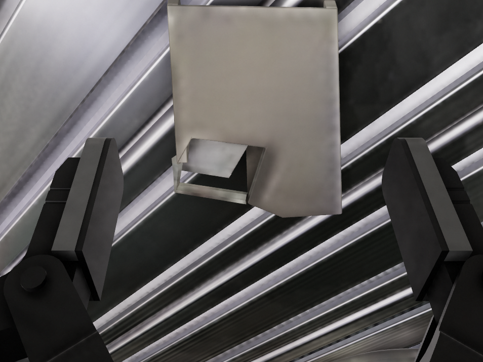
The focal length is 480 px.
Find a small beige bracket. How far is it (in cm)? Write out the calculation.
Position in the image: (233, 73)
Opposite edges: (252, 6), (256, 206)
Size in pixels = √((256 - 252)² + (206 - 6)²) = 200 px
Physical size ≈ 5.8 cm
Distance from the camera = focal length × physical size / size in pixels = 480 × 5.8 / 200 = 13.9 cm
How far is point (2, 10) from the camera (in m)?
0.150
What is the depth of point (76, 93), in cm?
15.7
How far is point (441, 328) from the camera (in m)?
0.090
